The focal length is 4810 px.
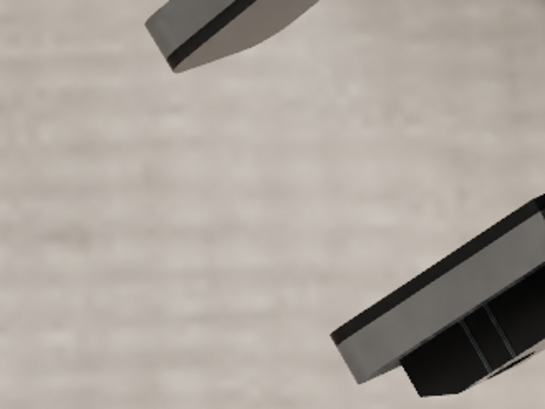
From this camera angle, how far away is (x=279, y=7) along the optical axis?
22.23 inches

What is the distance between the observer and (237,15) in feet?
1.821

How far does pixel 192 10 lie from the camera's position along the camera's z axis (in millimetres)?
559

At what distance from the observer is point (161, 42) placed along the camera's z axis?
563 millimetres
